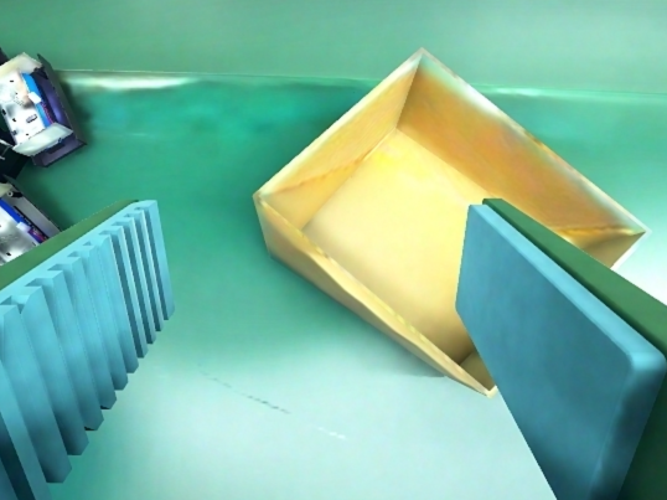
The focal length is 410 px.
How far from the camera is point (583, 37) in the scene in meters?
0.395

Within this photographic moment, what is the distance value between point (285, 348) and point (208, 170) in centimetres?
16.7

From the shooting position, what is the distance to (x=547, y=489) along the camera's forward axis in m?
0.332

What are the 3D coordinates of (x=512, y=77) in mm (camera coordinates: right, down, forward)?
(167, -162, 390)

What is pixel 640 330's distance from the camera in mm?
40

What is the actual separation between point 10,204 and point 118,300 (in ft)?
1.172

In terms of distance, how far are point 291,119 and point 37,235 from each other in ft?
0.746

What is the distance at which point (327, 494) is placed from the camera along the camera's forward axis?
0.331 metres

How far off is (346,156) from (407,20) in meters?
0.175

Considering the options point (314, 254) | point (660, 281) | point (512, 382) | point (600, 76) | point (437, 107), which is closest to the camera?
point (512, 382)

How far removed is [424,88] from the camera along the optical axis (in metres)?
0.310

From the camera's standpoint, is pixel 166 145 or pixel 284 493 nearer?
pixel 284 493

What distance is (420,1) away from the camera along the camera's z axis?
39.8cm

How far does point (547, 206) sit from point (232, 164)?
259 millimetres

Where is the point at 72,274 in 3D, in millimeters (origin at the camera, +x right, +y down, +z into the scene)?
(-33, 3, 52)

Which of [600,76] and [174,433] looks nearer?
[174,433]

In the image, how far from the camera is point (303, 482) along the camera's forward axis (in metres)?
0.331

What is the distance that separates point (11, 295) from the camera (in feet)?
0.145

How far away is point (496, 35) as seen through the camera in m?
0.395

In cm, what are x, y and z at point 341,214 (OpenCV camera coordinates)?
(0.7, -3.1, 35.1)

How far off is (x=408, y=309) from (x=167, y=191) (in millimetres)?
229

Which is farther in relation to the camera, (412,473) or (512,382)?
(412,473)

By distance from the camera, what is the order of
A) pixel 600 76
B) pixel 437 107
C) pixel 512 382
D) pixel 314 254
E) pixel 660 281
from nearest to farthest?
pixel 512 382
pixel 314 254
pixel 437 107
pixel 660 281
pixel 600 76
